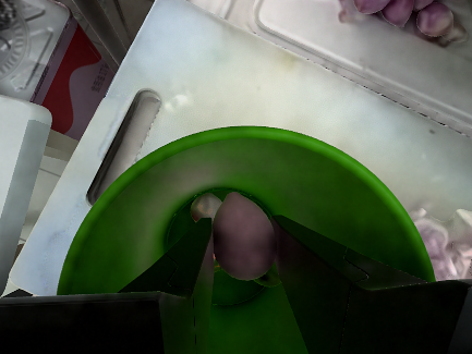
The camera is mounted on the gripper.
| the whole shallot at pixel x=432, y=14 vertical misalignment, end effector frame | 0.096m up |
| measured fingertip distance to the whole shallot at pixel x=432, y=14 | 0.215m |
